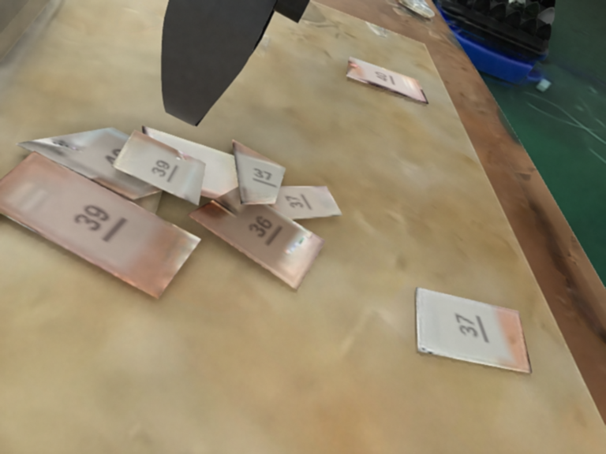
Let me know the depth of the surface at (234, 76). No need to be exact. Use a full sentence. By my estimate, the surface at (234, 76) is 17 centimetres from the camera.
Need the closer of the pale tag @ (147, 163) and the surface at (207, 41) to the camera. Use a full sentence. Of the pale tag @ (147, 163) and the surface at (207, 41), the camera is closer to the surface at (207, 41).
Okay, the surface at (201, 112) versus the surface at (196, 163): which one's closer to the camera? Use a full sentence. Of the surface at (196, 163) and the surface at (201, 112), the one nearer the lens is the surface at (201, 112).
